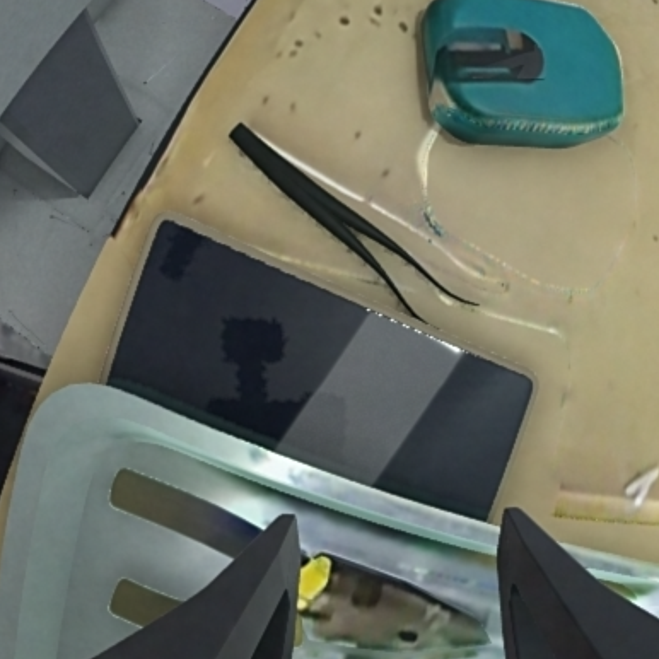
**Question:** So how far away from us is point (446, 605) in this picture?
**Answer:** From the lens, point (446, 605) is about 0.213 metres away.

**Question:** Under 0.41 metres from the camera, the black tweezers near (333, 222)?
**Answer:** yes

**Question:** what is distance of point (69, 62) to the camera
**Answer:** Measured from the camera, point (69, 62) is 0.447 metres away.

**Question:** Let me know the depth of point (169, 41).
**Answer:** The photo places point (169, 41) at a depth of 0.698 metres.

**Question:** Along the viewing direction, how far away is point (499, 480)?
**Answer:** The camera is separated from point (499, 480) by 0.218 metres.

**Question:** Work out how far point (355, 338) is from the camera's viewpoint.
**Answer:** Point (355, 338) has a depth from the camera of 0.212 metres.

**Question:** Estimate the distance between the camera and point (373, 523).
**Answer:** From the lens, point (373, 523) is about 0.218 metres away.

